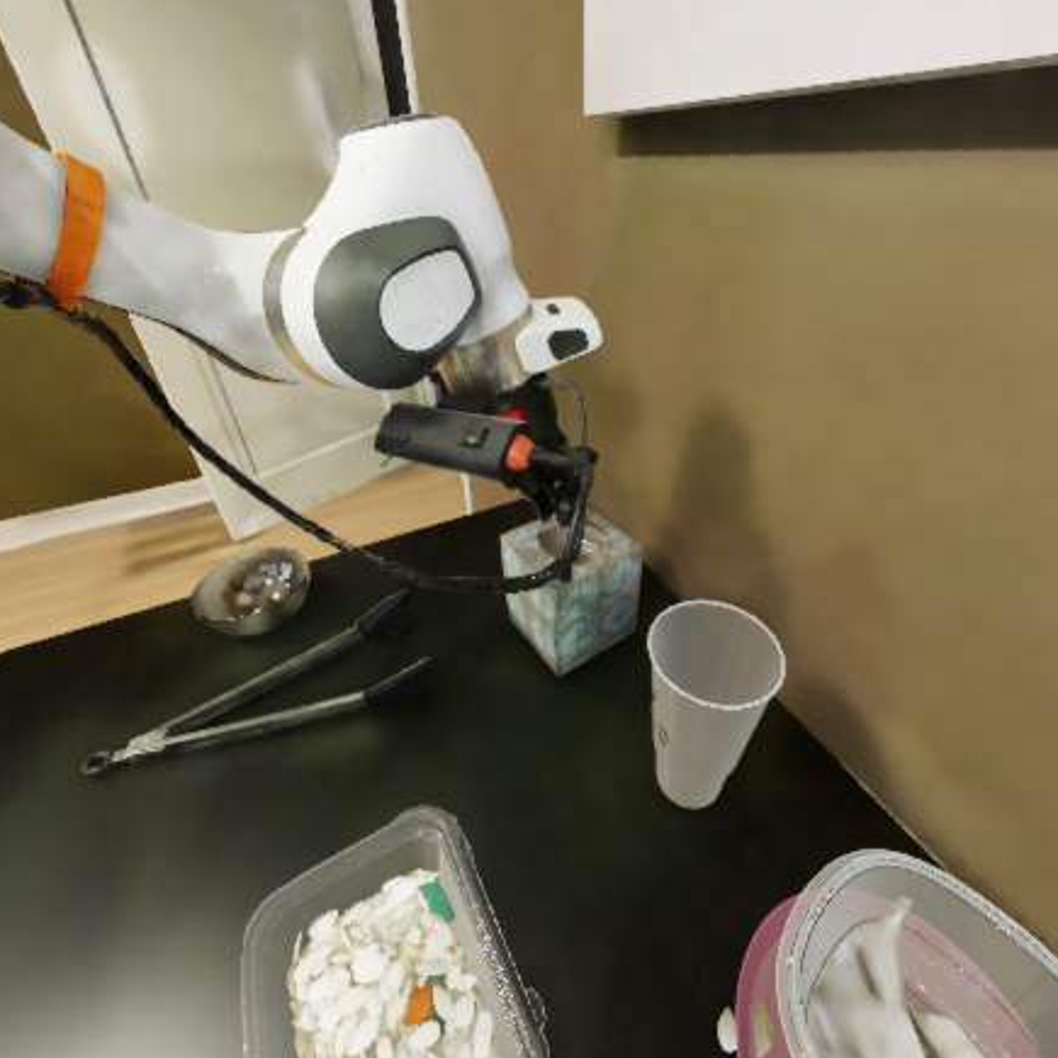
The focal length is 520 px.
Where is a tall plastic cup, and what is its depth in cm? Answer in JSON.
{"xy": [718, 643], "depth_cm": 43.8}
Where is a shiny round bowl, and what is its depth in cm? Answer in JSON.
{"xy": [234, 580], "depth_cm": 64.9}
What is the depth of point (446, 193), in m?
0.31
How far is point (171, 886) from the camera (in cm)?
40.6
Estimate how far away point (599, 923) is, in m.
0.39
